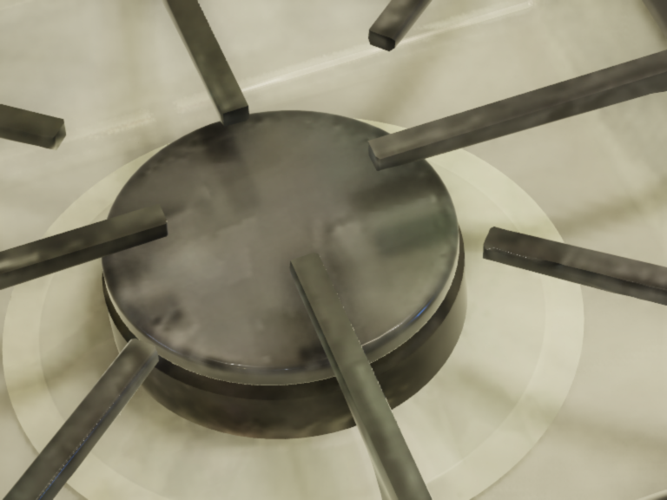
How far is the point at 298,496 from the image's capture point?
1.906ft

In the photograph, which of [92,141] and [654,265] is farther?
[92,141]

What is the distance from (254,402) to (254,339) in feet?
0.046

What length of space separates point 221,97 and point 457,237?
62 mm

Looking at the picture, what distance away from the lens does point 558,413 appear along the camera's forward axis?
59.7 centimetres

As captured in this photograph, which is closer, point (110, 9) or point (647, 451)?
point (647, 451)

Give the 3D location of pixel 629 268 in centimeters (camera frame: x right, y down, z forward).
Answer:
(6.2, 0.4, 55.7)

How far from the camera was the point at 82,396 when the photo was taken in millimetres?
602

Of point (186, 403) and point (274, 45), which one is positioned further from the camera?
point (274, 45)

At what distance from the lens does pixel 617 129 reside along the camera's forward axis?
0.651 meters

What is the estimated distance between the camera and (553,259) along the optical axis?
1.839 feet

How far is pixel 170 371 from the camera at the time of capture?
58.1cm

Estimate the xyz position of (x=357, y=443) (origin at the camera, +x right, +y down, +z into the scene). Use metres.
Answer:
(0.005, 0.043, 0.586)

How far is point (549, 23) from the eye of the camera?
0.677 meters

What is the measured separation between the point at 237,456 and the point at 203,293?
3.7 cm

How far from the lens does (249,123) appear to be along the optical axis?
2.021 ft

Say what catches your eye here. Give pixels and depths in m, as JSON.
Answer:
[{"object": "grate", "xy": [655, 75], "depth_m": 0.594}]

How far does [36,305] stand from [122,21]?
0.081 meters
